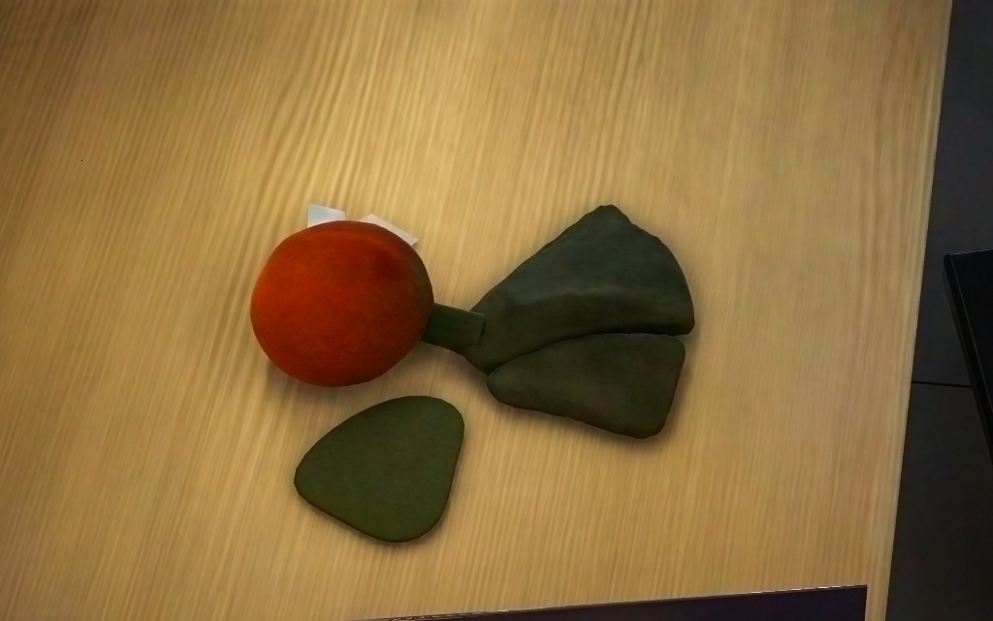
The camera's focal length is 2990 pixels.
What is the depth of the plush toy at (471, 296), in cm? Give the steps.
Real span ≈ 18.4 cm
Edge pixels: (265, 262), (690, 332)
Span in pixels = √((690 − 265)² + (332 − 262)²) = 431 px
Distance from the camera = focal length × real span ÷ span in pixels = 2990 × 18.4 ÷ 431 = 127.6 cm
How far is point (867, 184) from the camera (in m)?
1.336
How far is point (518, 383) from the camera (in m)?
1.254
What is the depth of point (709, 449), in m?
1.251
